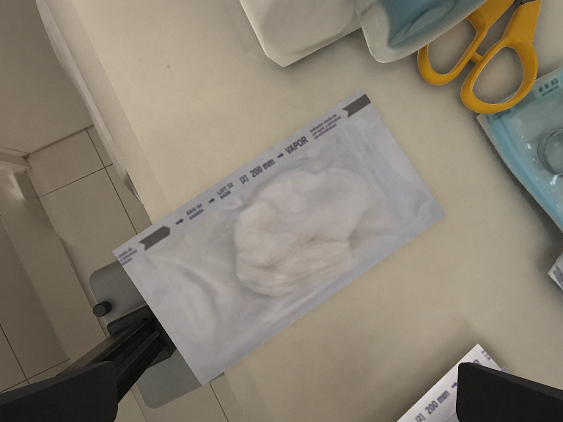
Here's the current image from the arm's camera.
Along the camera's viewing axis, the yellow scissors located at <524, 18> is 16.3 centimeters out.
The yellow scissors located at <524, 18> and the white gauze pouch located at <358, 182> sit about 14.0 centimeters from each other.
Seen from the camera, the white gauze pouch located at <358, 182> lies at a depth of 16.3 centimeters.
